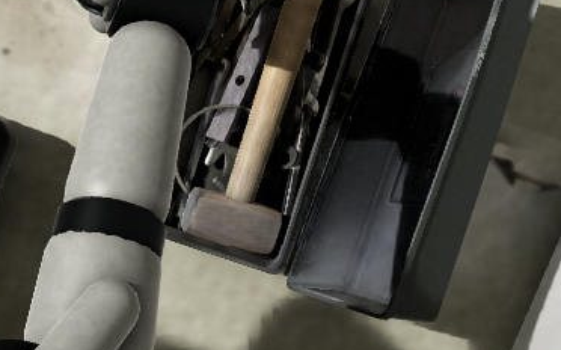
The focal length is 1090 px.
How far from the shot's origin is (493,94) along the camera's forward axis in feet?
2.922

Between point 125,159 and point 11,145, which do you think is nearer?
point 125,159

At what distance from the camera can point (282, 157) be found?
1.104 meters

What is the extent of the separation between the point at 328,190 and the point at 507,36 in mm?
231

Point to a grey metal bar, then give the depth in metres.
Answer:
(251,62), 1.069 metres

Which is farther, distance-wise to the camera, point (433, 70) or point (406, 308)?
point (433, 70)

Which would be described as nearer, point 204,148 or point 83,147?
point 83,147

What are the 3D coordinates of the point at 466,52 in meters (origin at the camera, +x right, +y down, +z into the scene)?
(0.169, -0.111, 0.978)

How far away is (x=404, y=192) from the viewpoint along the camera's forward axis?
0.991 m

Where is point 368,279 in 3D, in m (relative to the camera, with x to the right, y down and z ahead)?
(0.081, 0.096, 0.998)

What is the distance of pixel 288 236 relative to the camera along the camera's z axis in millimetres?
1007

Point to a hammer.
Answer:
(201, 216)

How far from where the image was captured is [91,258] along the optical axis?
0.594 m

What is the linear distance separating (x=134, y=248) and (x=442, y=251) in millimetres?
350

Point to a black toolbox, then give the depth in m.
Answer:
(474, 3), 1.001 m

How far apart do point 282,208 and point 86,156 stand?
458 mm

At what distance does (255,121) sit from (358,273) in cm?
17.3

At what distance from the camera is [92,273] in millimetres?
590

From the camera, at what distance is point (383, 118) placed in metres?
1.034

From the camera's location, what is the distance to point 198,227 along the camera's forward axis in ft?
3.360
